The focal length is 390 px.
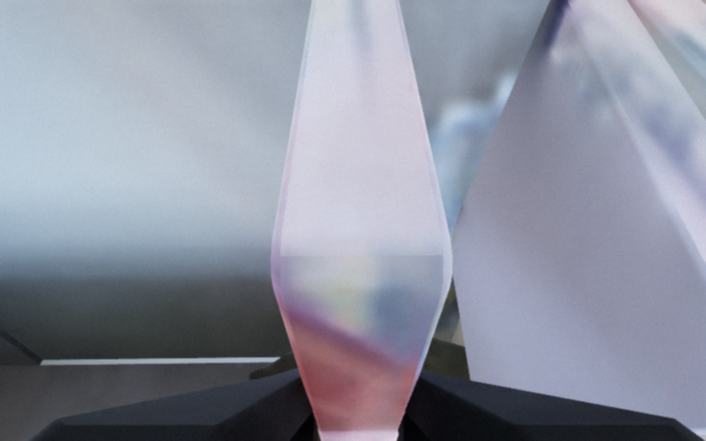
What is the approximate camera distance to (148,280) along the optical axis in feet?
1.819

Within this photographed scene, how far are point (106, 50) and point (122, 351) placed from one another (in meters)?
0.586

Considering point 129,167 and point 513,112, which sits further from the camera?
point 129,167

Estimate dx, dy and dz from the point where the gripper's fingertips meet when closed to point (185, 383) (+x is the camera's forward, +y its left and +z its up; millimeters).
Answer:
(590, 304, -247)

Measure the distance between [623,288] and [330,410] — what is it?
0.087 metres

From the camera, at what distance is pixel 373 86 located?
0.072m

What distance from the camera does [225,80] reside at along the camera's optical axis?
342 millimetres

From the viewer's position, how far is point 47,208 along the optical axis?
0.451 m

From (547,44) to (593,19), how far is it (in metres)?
0.018

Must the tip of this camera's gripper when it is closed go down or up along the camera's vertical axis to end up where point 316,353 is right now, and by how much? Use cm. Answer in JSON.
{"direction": "up", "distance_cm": 2.5}

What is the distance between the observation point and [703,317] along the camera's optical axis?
84 millimetres

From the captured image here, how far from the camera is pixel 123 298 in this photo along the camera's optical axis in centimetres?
58.6

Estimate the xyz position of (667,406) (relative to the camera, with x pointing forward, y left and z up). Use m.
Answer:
(0.094, -0.077, -0.045)

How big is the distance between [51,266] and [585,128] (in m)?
0.641

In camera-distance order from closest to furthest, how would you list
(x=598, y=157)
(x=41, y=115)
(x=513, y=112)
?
1. (x=598, y=157)
2. (x=513, y=112)
3. (x=41, y=115)

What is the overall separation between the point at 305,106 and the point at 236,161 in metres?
0.358

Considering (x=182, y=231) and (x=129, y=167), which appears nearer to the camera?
(x=129, y=167)

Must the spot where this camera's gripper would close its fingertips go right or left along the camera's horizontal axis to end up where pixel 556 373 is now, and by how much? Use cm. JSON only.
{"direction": "right", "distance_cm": 7.6}

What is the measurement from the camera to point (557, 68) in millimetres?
140

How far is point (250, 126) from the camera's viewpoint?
0.375 meters

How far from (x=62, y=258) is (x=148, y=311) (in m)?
0.149

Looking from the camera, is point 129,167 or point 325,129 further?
point 129,167

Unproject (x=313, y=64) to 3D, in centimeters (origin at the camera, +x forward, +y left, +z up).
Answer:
(7.8, 0.8, 3.1)

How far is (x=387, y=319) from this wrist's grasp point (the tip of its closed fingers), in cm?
6.4

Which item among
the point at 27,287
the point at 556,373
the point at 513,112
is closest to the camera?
the point at 556,373

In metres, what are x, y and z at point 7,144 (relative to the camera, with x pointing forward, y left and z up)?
(0.388, 0.346, 0.076)

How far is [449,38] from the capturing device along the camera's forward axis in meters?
0.318
